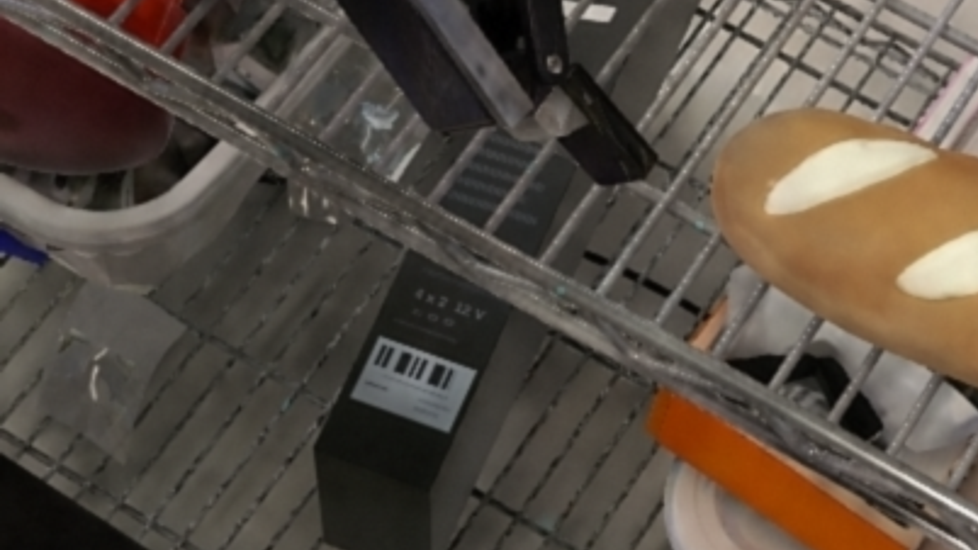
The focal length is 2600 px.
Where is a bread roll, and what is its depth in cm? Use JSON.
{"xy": [915, 281], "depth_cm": 73.9}
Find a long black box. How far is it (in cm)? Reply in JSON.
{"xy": [378, 507], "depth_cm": 128.9}
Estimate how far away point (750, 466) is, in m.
1.16
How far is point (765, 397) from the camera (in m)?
0.77
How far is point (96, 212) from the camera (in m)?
1.29
